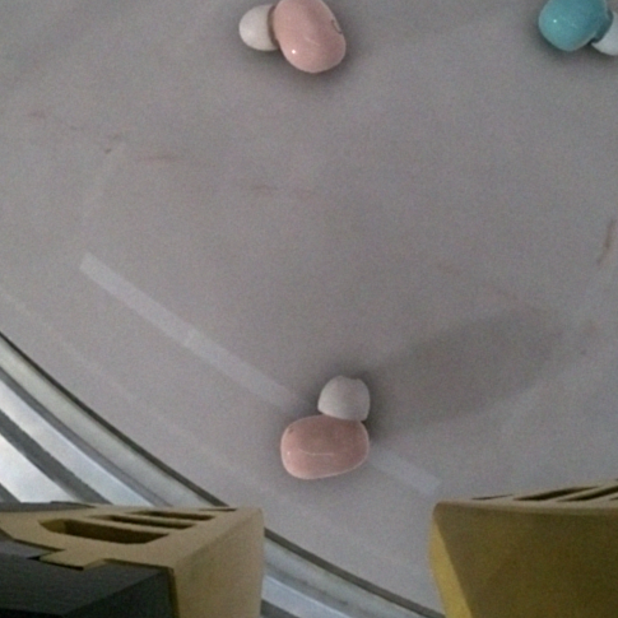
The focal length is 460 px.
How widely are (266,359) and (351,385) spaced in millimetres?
24

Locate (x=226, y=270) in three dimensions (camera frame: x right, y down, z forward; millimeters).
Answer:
(-21, -10, 116)

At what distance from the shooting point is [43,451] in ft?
0.458

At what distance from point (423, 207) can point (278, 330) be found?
0.155 ft

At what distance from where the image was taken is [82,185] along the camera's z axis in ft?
0.385

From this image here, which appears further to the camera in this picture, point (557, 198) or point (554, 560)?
point (557, 198)

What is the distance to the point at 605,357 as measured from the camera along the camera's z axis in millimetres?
107

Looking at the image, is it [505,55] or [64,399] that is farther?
[64,399]

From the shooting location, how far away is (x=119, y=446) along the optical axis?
131 millimetres

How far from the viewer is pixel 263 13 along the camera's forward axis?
0.095m

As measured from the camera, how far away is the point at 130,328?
4.74 inches

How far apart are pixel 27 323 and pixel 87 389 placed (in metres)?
0.029

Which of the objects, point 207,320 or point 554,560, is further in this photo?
point 207,320

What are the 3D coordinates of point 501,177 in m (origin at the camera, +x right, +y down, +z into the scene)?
(0.048, -0.032, 0.105)

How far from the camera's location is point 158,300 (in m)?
0.119

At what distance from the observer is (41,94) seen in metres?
0.116

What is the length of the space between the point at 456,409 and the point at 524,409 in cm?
1.9
